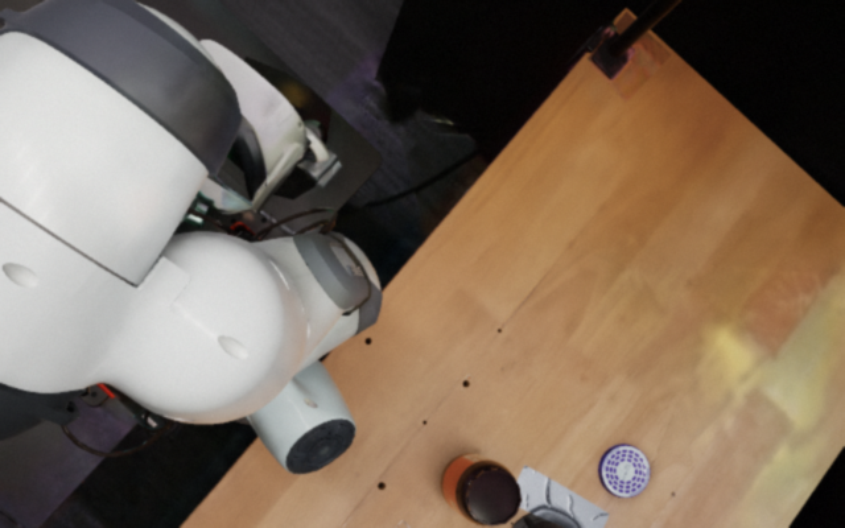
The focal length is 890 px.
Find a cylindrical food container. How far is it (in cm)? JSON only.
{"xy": [493, 493], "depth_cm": 96.4}
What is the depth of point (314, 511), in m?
1.05
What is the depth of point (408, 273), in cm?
110.0
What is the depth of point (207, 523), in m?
1.03
